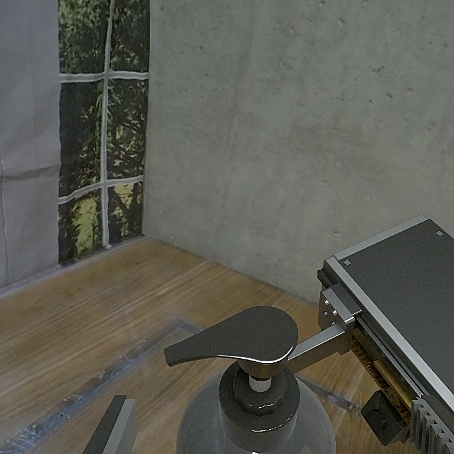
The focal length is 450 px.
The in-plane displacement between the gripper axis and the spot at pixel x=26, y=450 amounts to 213 mm left and 208 mm down.
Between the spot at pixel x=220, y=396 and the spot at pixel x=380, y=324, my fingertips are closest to the spot at pixel x=220, y=396.
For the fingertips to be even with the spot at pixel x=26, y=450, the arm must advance 284 mm.
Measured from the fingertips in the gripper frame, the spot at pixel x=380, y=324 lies 69 mm right, 12 mm down and 107 mm forward.
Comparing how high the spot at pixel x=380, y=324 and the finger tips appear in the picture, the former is higher.
